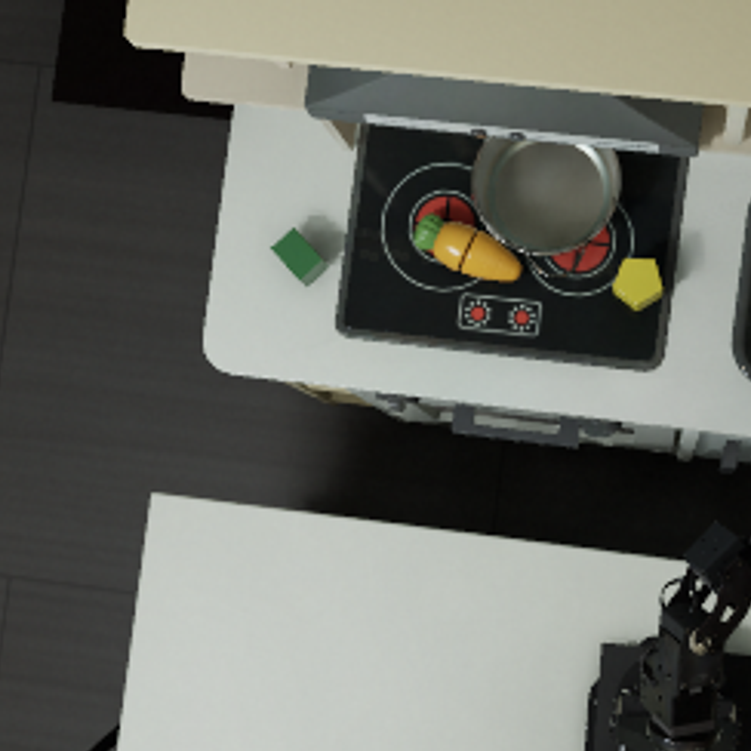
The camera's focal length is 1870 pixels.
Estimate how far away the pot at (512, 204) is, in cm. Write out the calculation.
Physical size ≈ 11.4 cm
Edge pixels: (474, 202), (609, 216)
Apparent size = √((609 - 474)² + (216 - 202)²) = 136 px
Distance from the camera = focal length × physical size / apparent size = 1870 × 11.4 / 136 = 156.8 cm
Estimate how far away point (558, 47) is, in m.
1.17
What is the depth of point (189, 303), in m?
2.17
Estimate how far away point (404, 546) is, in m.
1.69
